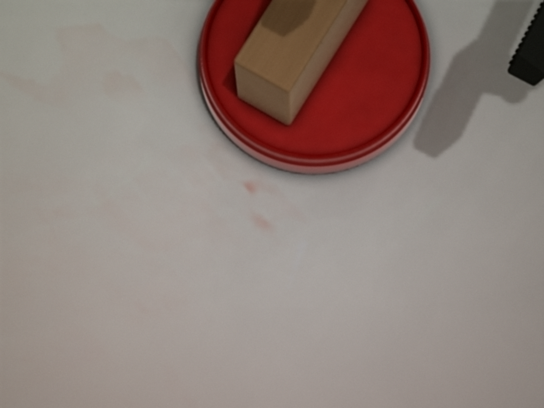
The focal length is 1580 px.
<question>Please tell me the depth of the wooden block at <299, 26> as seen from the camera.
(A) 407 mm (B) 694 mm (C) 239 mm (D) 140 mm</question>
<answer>A</answer>
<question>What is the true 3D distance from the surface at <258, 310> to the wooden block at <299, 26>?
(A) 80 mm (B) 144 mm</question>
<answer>A</answer>
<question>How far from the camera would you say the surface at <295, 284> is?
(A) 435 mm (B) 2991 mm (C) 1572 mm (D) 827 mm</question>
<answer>A</answer>
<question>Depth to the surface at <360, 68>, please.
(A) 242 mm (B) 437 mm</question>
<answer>B</answer>
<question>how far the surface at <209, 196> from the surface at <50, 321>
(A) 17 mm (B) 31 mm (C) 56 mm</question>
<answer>C</answer>
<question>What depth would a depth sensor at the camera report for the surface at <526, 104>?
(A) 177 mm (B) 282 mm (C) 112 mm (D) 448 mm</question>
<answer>D</answer>
